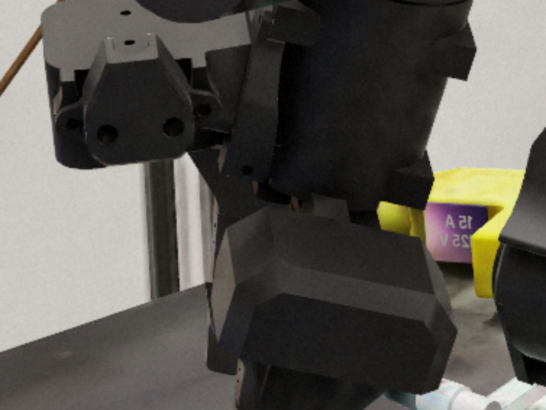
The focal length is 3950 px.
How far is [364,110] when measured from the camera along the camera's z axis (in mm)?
1086

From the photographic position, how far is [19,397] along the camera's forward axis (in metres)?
1.47

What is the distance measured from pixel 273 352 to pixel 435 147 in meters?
1.86

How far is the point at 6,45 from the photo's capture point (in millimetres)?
2430

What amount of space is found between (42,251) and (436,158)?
0.48 metres

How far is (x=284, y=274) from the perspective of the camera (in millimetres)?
1037

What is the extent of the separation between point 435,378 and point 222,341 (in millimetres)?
58

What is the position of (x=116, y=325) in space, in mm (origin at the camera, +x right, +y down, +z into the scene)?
(-60, 46, 1523)

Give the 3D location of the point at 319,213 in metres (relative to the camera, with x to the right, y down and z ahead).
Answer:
(0.013, 0.002, 1.086)

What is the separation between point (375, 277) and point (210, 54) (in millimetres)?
83

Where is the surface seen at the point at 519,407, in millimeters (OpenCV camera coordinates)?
(87, 71, 1388)

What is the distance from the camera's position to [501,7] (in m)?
2.93

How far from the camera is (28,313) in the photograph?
8.241ft

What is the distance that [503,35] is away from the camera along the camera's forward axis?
2.94 metres

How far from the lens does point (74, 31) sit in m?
1.10

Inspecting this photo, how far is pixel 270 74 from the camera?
3.547 feet
